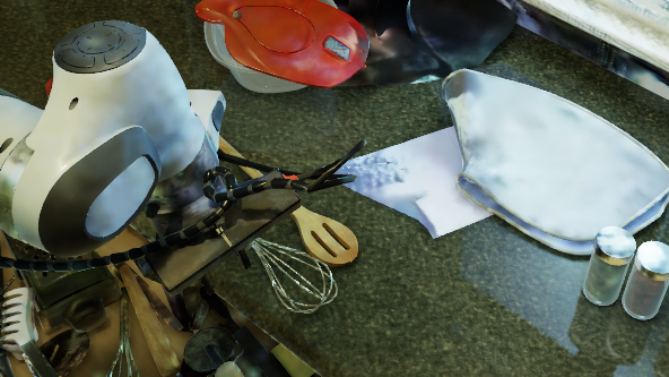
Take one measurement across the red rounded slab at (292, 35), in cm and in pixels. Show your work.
Physical size: about 23.6 cm
Opposite edges: (196, 5), (366, 58)
Size in the image = sqrt((366 - 196)^2 + (58 - 5)^2) = 178 px
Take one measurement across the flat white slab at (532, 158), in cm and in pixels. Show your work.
Physical size: about 28.9 cm
Opposite edges: (449, 112), (649, 223)
Size in the image = sqrt((649 - 449)^2 + (223 - 112)^2) = 229 px
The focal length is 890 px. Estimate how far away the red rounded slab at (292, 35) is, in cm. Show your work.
Distance from the camera = focal length * physical size / size in the image = 890 * 23.6 / 178 = 118.0 cm
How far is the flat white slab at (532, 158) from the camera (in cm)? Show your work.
Distance from the camera = focal length * physical size / size in the image = 890 * 28.9 / 229 = 112.3 cm
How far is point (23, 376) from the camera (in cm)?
106.9
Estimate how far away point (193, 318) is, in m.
1.126
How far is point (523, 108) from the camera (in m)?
1.201
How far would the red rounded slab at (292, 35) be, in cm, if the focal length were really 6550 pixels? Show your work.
Distance from the camera = focal length * physical size / size in the image = 6550 * 23.6 / 178 = 868.4 cm
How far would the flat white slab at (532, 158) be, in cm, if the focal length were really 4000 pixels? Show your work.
Distance from the camera = focal length * physical size / size in the image = 4000 * 28.9 / 229 = 504.8 cm
